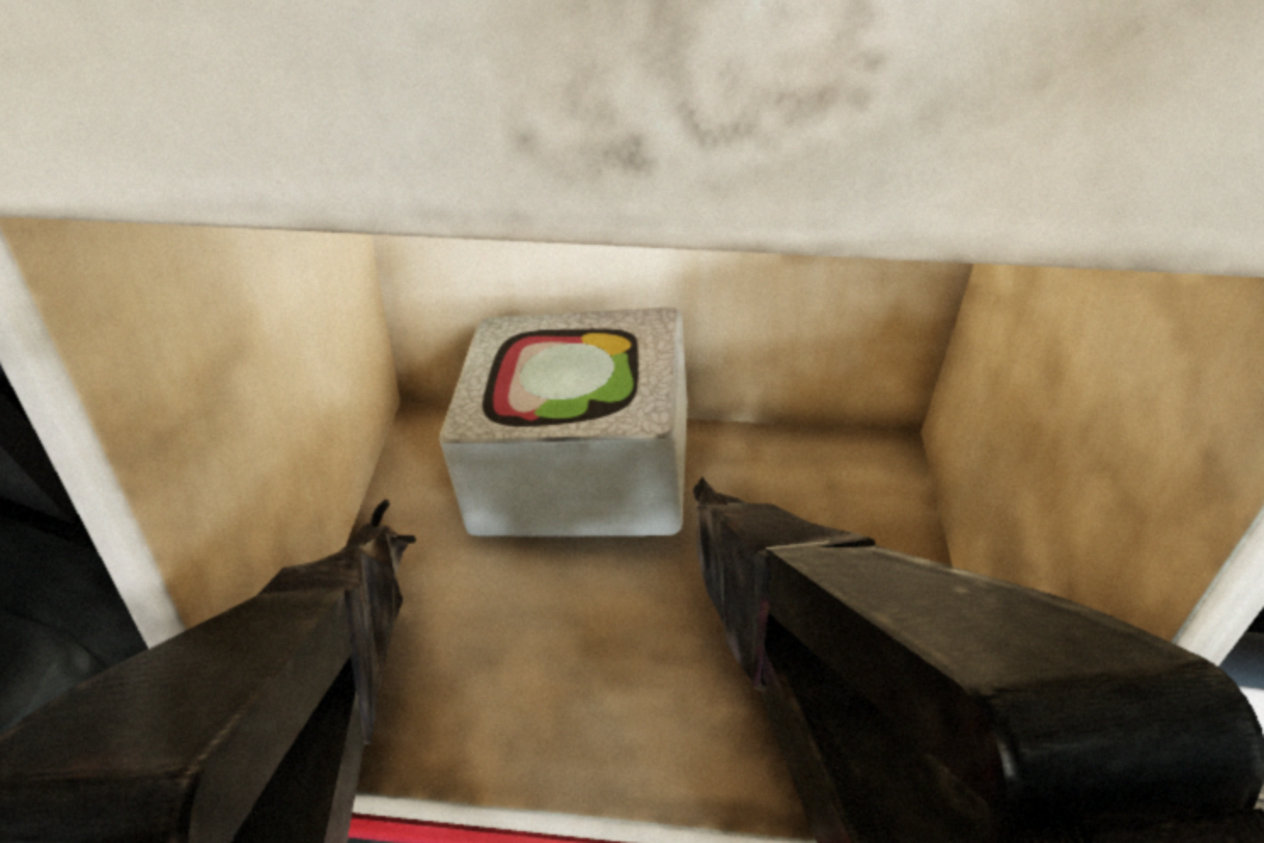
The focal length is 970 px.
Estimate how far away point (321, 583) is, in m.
0.123
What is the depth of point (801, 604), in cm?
11.1
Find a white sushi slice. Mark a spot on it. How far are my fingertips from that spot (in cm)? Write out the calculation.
Where the fingertips would meet: at (554, 524), depth ≈ 15.1 cm
White sushi slice: at (527, 403), depth ≈ 15.6 cm
Forward = object depth - fingertip depth = 15.6 - 15.1 = 0.5 cm
Right of the fingertips ≈ -0.4 cm
Down from the fingertips ≈ -1.9 cm
Distance = √(forward² + right² + down²) = √(0.5² + (-0.4)² + (-1.9)²) = 2.0 cm
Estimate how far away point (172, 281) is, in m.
0.103
